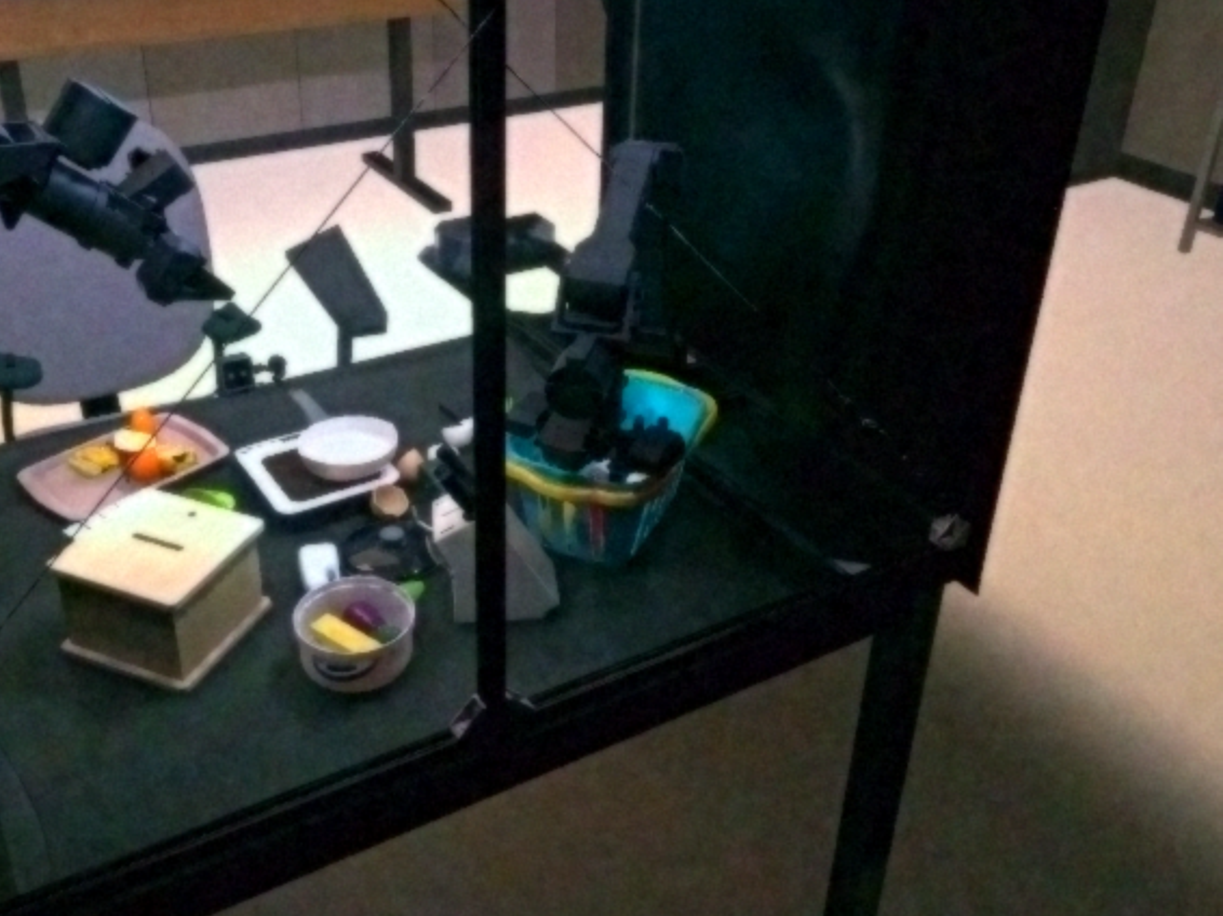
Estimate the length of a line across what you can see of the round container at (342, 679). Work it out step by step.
Actual size: about 11.4 cm
Opposite edges: (293, 632), (412, 632)
Apparent size = 412 - 293 = 119 px
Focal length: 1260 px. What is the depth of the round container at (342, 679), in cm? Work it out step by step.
Distance = focal length * actual size / apparent size = 1260 * 11.4 / 119 = 120.7 cm
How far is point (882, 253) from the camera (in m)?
1.435
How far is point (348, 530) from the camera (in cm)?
143.8
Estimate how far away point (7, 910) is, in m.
0.968
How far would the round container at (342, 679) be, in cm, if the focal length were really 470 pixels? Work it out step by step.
Distance = focal length * actual size / apparent size = 470 * 11.4 / 119 = 45.0 cm
